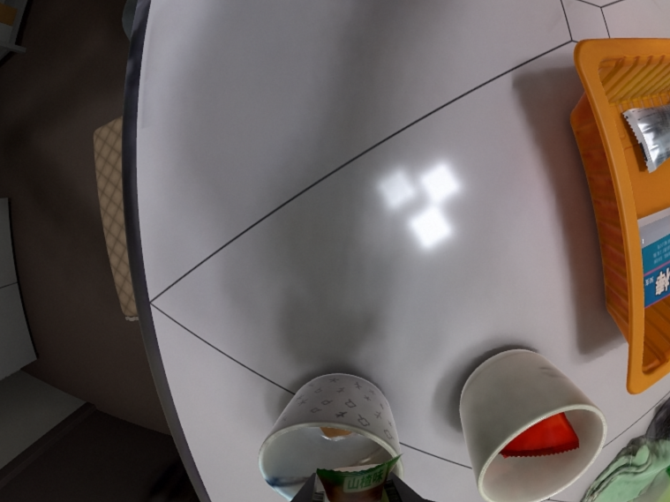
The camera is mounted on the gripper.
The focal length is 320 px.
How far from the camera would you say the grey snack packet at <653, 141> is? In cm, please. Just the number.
13.7
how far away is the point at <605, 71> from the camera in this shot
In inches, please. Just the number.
4.2
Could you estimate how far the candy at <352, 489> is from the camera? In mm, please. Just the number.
83
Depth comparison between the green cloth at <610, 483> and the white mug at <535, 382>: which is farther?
green cloth
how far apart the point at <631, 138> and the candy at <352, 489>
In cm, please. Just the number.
27.0
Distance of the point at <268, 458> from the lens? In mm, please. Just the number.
161
